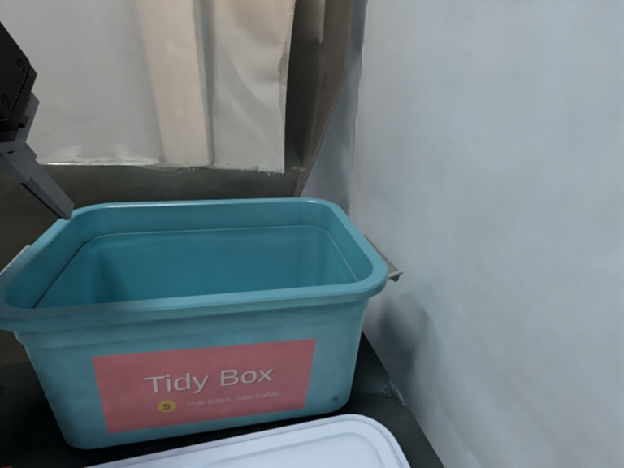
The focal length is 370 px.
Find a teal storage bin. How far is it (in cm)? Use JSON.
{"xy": [248, 332], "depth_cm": 26.5}
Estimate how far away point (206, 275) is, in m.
0.423
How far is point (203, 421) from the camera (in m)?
0.299
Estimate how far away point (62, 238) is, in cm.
32.3
